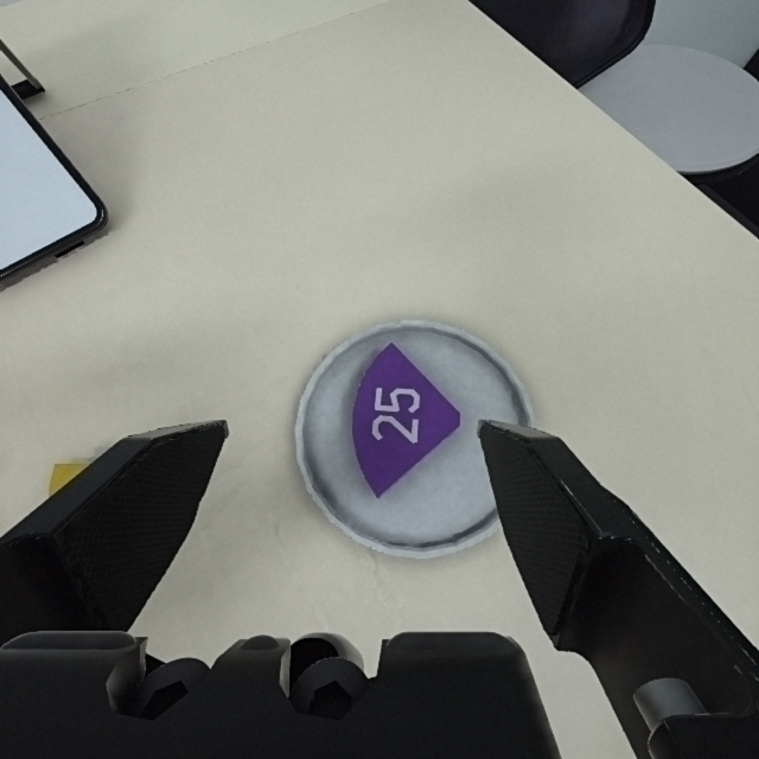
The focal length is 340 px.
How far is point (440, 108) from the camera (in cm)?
26.7
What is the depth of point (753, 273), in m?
0.200
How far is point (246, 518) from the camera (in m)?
0.165
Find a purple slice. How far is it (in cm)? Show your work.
Location: (383, 420)
Opposite edges: (354, 449), (429, 382)
Apparent size = sqrt((429 - 354)^2 + (449 - 382)^2) = 101 px
Actual size: about 4.7 cm
Depth = focal length * actual size / apparent size = 340 * 4.7 / 101 = 15.8 cm
